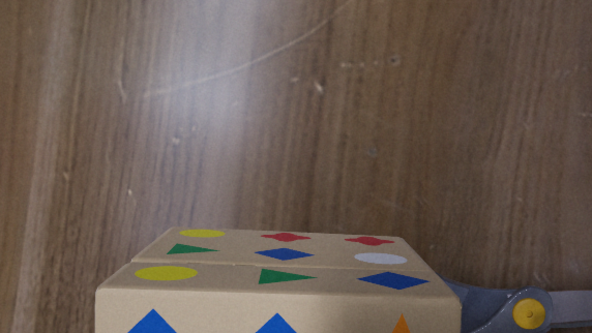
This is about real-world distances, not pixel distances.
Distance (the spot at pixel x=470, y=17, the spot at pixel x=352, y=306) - 24.4 centimetres.
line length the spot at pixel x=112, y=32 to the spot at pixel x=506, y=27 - 19.0 centimetres.
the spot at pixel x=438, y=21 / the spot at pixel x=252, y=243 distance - 21.1 centimetres.
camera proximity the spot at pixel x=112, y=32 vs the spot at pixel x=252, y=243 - The spot at pixel x=252, y=243.
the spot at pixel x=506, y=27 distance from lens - 30.6 centimetres.
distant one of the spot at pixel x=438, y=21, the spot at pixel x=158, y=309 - The spot at pixel x=438, y=21.
